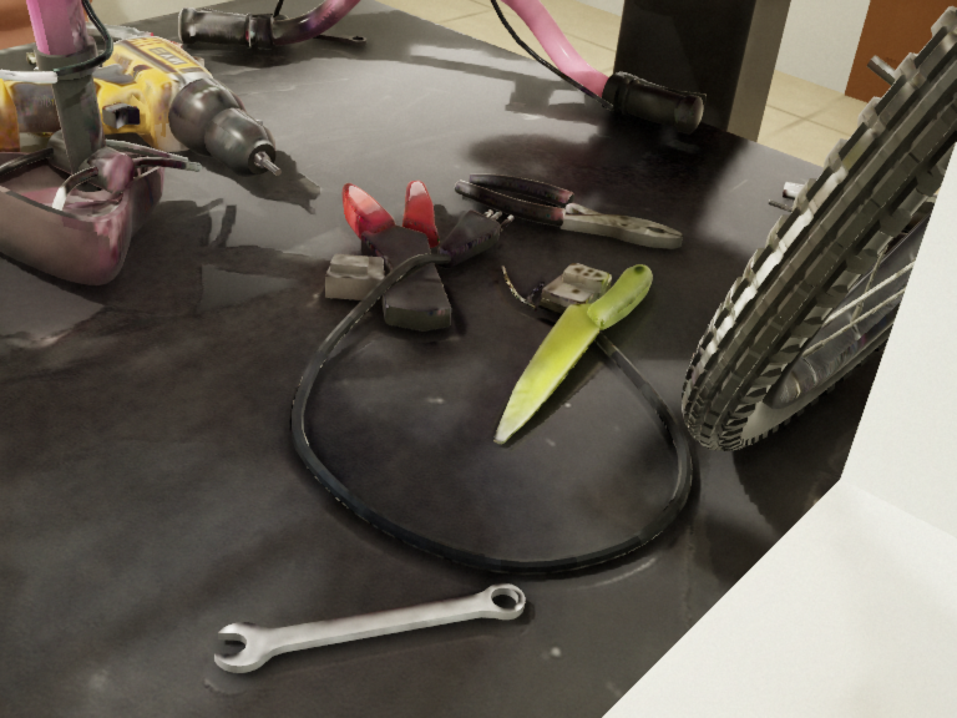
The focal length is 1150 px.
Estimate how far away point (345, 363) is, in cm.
67.8
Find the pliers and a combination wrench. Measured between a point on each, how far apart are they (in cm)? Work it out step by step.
Pliers: pixel (629, 228), depth ≈ 83.6 cm
Combination wrench: pixel (249, 633), depth ≈ 49.2 cm
Gap across the image ≈ 29.7 cm
Depth gap = 83.6 - 49.2 = 34.4 cm
Straight-line distance = sqrt(gap across the image^2 + depth gap^2) = sqrt(29.7^2 + 34.4^2) = 45.4 cm
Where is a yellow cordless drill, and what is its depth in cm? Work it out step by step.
Location: (173, 87)
Edges: (177, 151), (204, 67)
Size in pixels = sqrt((204 - 177)^2 + (151 - 67)^2) = 88 px
Real size ≈ 6.8 cm
Distance from the camera = focal length * real size / size in pixels = 1150 * 6.8 / 88 = 88.9 cm
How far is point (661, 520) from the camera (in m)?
0.576
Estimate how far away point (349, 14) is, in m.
1.217
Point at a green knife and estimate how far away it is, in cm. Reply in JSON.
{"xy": [637, 283], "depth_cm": 75.2}
